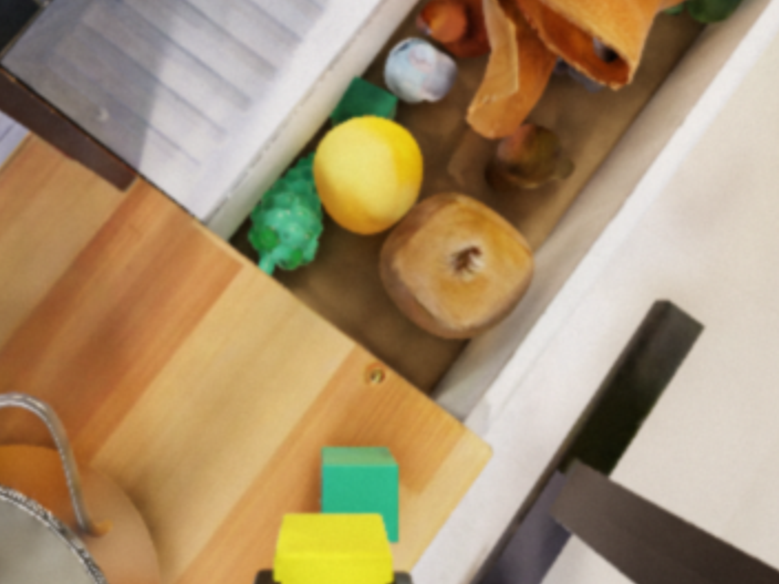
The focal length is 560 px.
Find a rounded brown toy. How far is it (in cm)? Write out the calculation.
Position in the image: (450, 288)
Endpoints: (405, 217), (506, 318)
Apparent size = √((506 − 405)² + (318 − 217)²) = 143 px
Actual size ≈ 7.3 cm
Depth = focal length × actual size ÷ apparent size = 560 × 7.3 ÷ 143 = 28.6 cm
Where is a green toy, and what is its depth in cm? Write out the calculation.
Position in the image: (286, 233)
Endpoints: (250, 217), (320, 210)
Apparent size = √((320 − 250)² + (217 − 210)²) = 70 px
Actual size ≈ 4.1 cm
Depth = focal length × actual size ÷ apparent size = 560 × 4.1 ÷ 70 = 32.8 cm
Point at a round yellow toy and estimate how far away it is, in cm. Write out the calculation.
Position in the image: (370, 184)
Endpoints: (368, 117), (368, 234)
Apparent size = 234 − 117 = 117 px
Actual size ≈ 6.2 cm
Depth = focal length × actual size ÷ apparent size = 560 × 6.2 ÷ 117 = 29.7 cm
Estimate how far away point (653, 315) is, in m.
0.81
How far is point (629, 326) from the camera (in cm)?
83.4
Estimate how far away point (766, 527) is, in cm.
81.6
